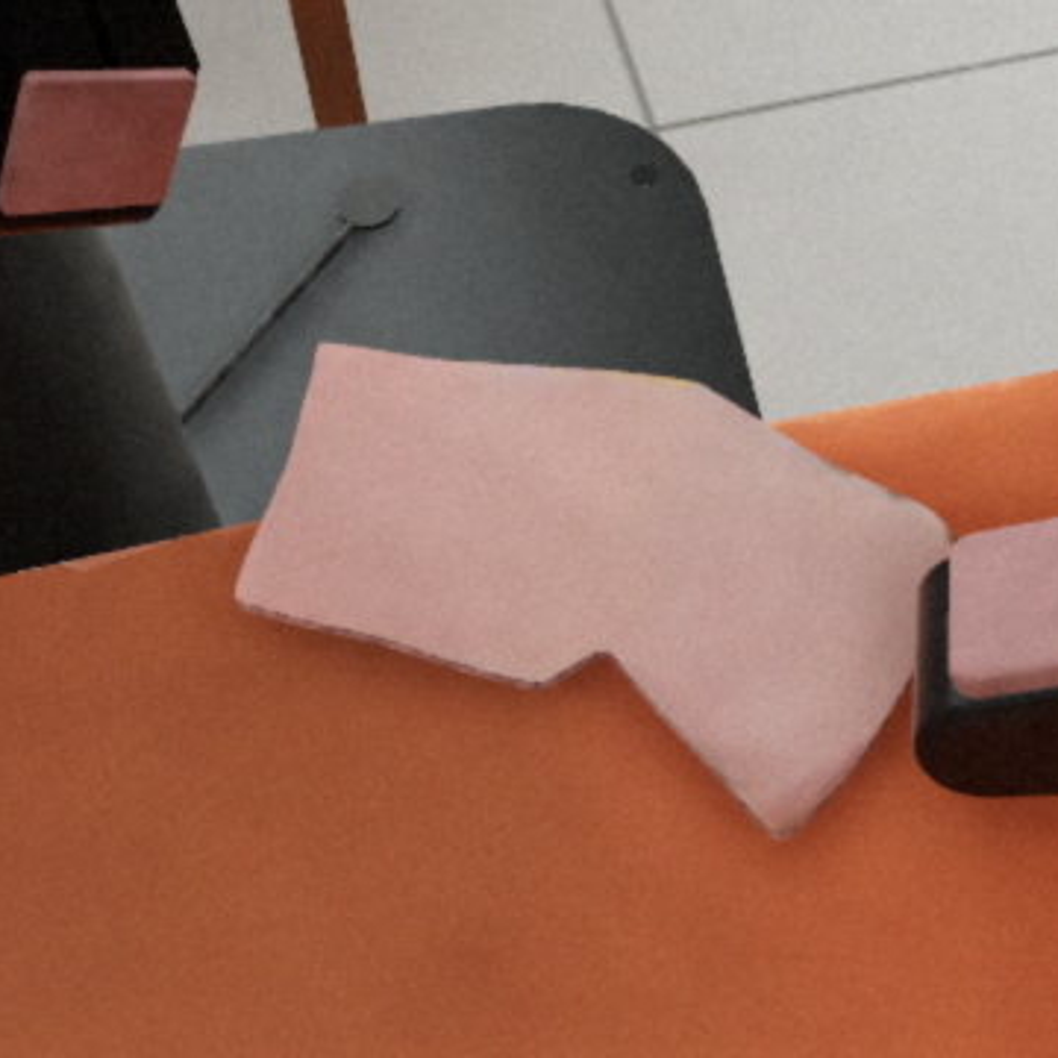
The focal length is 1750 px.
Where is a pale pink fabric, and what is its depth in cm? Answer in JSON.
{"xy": [733, 553], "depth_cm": 21.7}
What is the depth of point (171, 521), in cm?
38.2
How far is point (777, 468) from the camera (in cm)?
22.4
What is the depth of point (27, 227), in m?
0.220
